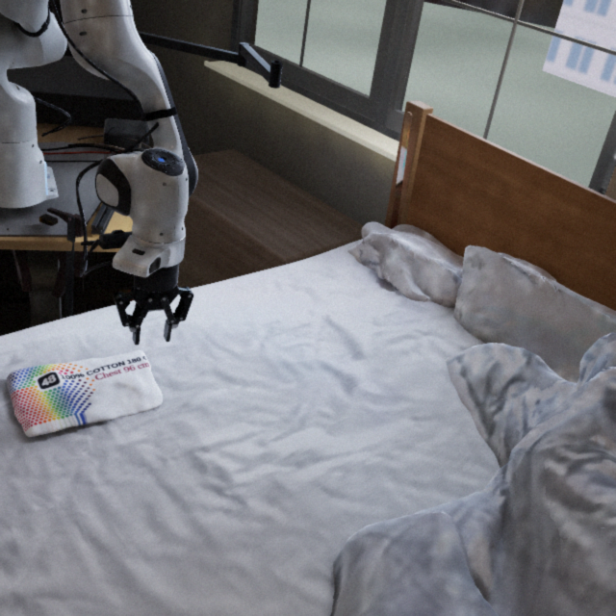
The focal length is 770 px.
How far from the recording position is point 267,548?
1149mm

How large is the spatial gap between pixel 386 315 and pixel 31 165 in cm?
83.3

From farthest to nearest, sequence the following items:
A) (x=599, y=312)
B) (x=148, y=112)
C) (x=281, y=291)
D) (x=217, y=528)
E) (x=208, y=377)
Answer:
(x=281, y=291)
(x=599, y=312)
(x=208, y=377)
(x=148, y=112)
(x=217, y=528)

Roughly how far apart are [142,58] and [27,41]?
0.374 m

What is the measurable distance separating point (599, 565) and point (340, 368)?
2.362 ft

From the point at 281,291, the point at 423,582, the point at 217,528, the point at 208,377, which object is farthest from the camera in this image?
the point at 281,291

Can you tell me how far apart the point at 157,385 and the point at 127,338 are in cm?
17.1

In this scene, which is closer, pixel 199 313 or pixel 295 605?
pixel 295 605

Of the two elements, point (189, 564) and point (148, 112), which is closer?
point (189, 564)

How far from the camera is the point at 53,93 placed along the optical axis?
6.809 feet

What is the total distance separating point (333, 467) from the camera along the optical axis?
1.314 metres

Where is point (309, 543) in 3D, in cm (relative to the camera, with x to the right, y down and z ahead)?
(0.2, 35.5, 116.8)

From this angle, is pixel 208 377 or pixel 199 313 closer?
pixel 208 377

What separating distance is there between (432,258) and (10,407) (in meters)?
1.004

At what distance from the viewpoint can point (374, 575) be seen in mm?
1033

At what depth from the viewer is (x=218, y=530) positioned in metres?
1.160

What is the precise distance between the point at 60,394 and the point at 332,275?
759 millimetres

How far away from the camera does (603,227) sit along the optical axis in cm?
166.6

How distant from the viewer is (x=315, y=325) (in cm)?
167.9

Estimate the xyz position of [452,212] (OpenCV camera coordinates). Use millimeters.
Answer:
(371, -245, 1982)

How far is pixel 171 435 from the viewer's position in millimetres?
1323

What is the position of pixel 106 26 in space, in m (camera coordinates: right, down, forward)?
(-0.311, -0.434, 1.195)

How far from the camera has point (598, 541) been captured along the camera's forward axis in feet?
3.149
